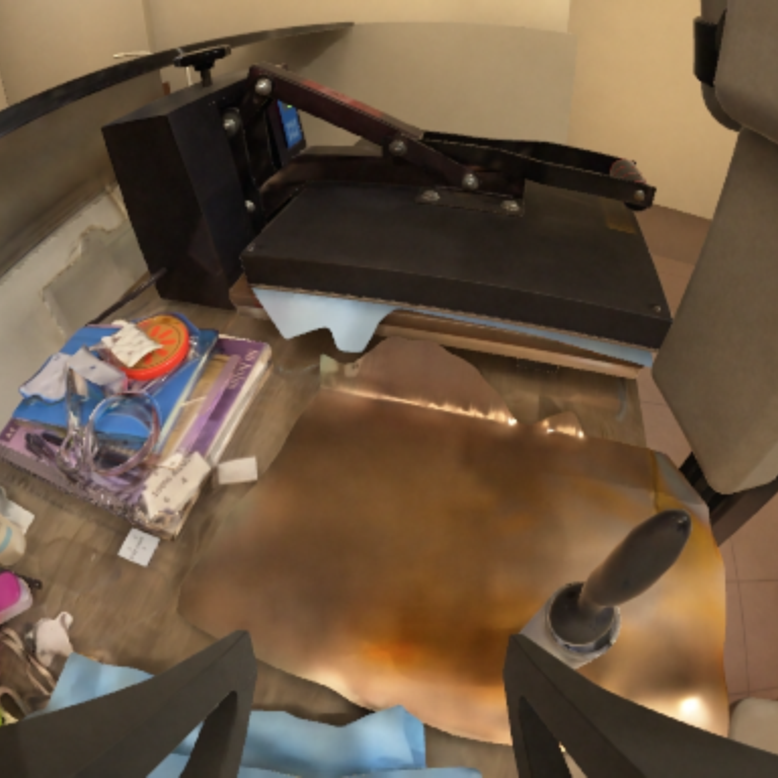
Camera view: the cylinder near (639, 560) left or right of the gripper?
right
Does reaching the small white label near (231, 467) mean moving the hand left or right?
left
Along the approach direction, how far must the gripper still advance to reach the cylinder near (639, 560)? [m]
approx. 0.031m
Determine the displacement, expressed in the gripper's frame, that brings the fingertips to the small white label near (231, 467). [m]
0.135m left, 0.055m down, 0.270m forward
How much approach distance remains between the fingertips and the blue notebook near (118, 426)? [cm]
approx. 24.4cm
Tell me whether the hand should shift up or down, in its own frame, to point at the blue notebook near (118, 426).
down
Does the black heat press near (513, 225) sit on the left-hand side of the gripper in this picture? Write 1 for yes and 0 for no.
0
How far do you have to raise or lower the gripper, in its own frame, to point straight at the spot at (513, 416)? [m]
0.022m down
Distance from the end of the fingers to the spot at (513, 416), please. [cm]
approx. 33.6cm
